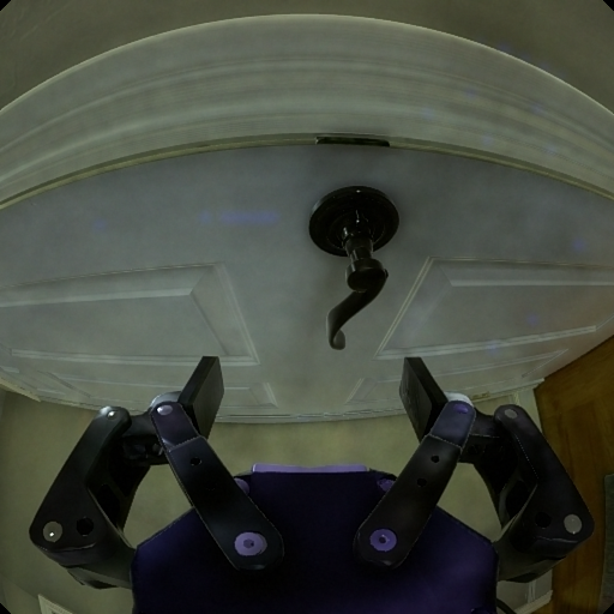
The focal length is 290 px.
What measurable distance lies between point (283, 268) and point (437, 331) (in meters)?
0.25

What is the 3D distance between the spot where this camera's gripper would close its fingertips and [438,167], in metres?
0.14

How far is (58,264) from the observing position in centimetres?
20.9

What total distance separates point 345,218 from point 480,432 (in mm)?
151

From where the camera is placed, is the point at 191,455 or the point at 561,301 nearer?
the point at 191,455

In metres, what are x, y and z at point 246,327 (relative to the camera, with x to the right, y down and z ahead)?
(-0.071, 0.025, 0.339)

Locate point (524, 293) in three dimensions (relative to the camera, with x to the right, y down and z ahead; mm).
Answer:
(274, -17, 299)

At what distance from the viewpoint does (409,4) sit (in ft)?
0.24

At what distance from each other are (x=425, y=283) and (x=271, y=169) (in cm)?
20.4

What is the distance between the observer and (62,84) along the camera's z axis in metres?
0.07

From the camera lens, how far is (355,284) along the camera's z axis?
176 mm

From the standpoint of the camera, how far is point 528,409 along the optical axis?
35.05 inches

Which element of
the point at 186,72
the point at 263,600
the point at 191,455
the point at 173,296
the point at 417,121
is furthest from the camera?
the point at 173,296

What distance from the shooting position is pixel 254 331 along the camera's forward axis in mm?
344

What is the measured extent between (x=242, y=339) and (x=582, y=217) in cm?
42.5

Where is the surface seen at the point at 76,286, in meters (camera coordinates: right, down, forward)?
(-0.255, -0.023, 0.254)

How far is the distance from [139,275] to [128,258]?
0.129 ft

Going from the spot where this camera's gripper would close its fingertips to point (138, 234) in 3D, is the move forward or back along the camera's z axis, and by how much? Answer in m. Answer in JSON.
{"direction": "forward", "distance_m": 0.051}

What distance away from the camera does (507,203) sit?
0.18m

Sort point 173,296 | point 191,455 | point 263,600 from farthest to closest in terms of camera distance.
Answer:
point 173,296, point 191,455, point 263,600

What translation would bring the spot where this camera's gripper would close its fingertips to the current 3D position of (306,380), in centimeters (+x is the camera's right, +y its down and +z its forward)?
(-0.3, 10.9, 38.6)

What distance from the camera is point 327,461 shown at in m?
0.84

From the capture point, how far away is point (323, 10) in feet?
0.26

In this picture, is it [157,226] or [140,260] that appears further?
[140,260]

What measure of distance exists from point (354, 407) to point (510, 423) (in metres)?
0.76

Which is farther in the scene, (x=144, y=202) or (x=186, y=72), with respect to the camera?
(x=144, y=202)

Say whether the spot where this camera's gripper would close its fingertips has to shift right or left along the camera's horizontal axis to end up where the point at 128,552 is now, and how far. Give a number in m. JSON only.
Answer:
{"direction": "left", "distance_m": 0.045}
